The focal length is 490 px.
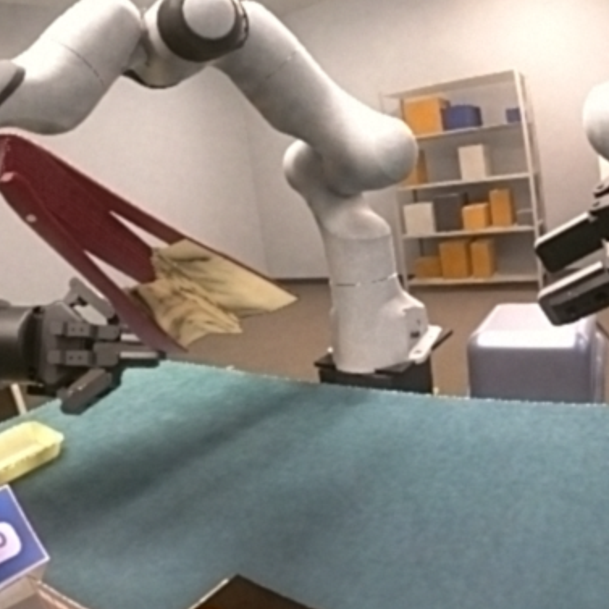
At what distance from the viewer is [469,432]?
0.528 meters

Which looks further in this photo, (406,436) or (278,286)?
(406,436)

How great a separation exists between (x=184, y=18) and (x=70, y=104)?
157 millimetres

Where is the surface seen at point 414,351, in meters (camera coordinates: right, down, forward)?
(0.179, 0.078, 0.790)

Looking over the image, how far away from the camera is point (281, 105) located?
636 millimetres

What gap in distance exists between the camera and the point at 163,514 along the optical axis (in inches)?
18.38

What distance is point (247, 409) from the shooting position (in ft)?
2.307

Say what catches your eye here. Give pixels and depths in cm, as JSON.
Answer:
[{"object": "folding hand fan", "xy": [191, 302], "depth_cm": 32.1}]

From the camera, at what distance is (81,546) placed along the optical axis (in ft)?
1.367

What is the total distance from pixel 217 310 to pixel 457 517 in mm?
271

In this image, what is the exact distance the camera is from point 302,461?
1.770 ft

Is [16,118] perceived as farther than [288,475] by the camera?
No

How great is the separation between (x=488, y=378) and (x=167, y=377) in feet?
1.874

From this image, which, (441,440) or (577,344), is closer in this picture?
(441,440)

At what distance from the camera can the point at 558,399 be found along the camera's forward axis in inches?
27.16

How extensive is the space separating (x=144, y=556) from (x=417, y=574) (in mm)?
244

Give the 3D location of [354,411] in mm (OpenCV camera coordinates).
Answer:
(65, 143, 643)

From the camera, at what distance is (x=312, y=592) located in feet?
1.109
